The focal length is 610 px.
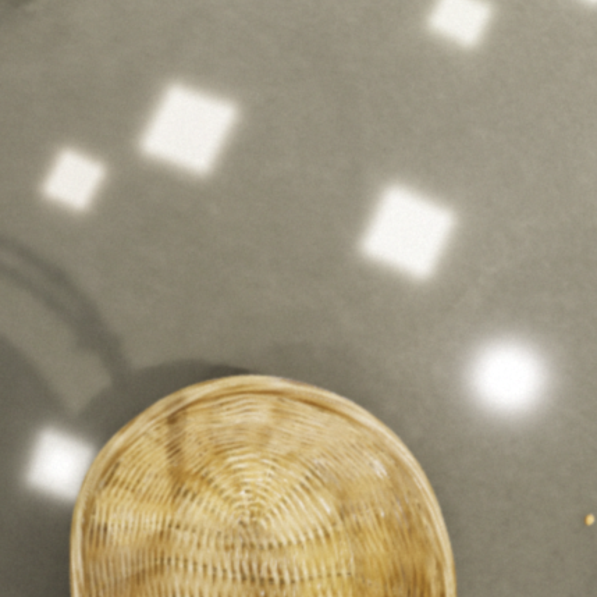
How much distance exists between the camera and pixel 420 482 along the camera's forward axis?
8.65 inches

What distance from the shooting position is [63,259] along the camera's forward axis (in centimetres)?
27.4

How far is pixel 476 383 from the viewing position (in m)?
0.281

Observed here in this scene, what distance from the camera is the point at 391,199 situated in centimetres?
28.4

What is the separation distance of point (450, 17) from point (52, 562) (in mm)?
343

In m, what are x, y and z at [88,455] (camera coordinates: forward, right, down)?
(0.268, -0.101, 0.070)

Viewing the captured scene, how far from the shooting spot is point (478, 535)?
0.277m

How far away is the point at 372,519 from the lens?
0.252 meters

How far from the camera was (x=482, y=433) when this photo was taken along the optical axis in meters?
0.280

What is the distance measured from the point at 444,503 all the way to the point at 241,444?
4.08 inches

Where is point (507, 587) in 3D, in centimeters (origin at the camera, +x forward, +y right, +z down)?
(27.6, 10.9, 14.9)

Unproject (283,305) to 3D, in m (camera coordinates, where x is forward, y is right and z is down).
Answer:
(0.278, -0.007, 0.003)

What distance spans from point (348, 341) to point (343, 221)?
5.6cm

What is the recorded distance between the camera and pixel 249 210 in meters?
0.280

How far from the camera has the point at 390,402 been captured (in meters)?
0.278
